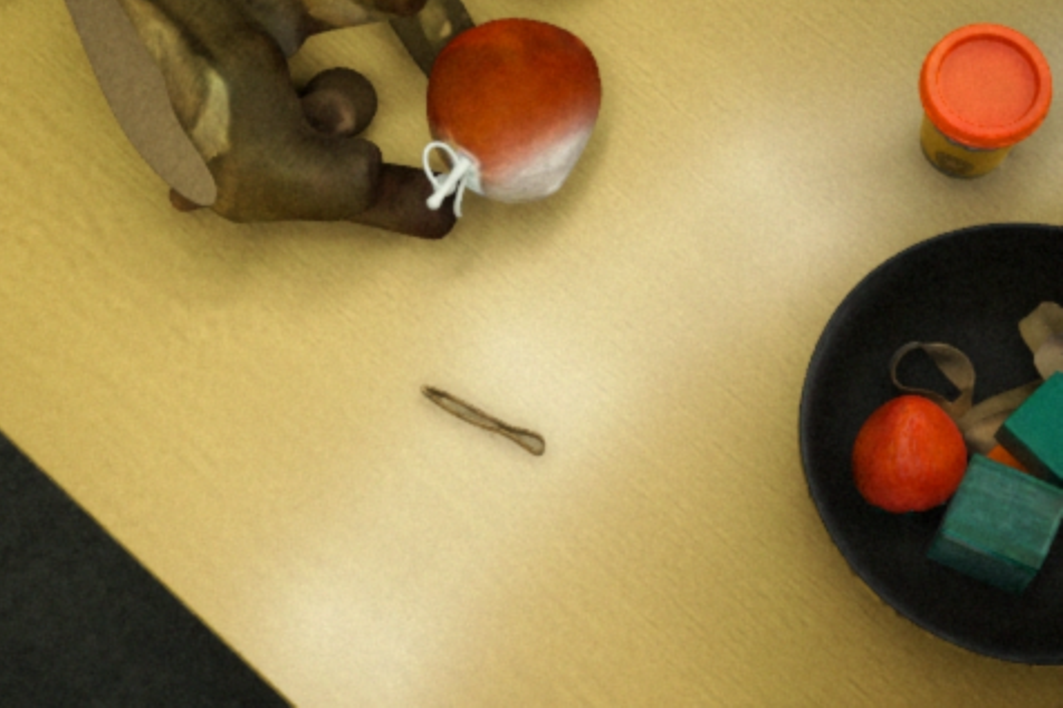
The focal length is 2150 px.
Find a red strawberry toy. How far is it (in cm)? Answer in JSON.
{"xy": [889, 470], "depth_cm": 81.9}
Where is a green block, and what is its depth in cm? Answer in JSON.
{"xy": [983, 537], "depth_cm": 81.4}
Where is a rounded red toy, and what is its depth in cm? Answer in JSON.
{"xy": [483, 99], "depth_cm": 85.1}
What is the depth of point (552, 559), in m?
0.86
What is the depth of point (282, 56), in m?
0.87
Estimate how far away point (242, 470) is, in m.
0.89
